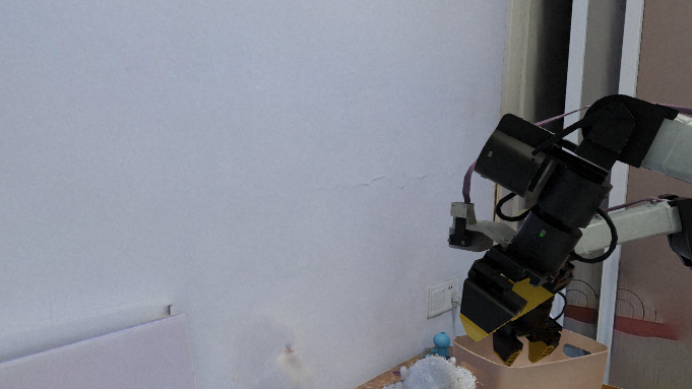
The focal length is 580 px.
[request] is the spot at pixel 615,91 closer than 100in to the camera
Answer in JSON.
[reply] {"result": true}
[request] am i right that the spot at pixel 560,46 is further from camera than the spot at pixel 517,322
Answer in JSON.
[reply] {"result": true}
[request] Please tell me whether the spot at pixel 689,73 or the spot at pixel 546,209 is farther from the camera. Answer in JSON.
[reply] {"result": "spot at pixel 689,73"}
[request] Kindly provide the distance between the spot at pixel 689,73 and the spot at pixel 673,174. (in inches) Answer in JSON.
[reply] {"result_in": 42.2}
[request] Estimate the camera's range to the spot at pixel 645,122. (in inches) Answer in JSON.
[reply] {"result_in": 21.3}
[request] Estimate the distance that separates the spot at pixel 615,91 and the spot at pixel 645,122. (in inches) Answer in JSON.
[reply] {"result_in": 44.8}
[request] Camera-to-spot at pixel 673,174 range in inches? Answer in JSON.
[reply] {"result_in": 21.4}
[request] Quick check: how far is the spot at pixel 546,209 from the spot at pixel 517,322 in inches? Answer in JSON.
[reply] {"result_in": 22.2}
